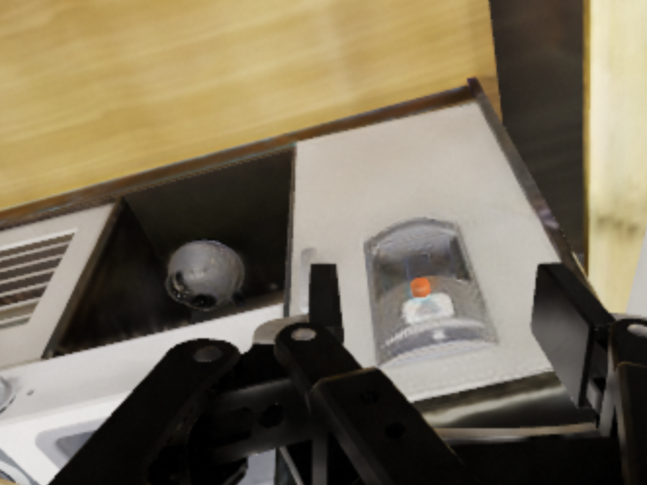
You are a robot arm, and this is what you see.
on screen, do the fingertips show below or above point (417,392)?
above

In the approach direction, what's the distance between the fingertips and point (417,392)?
11.1 in

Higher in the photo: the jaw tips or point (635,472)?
the jaw tips

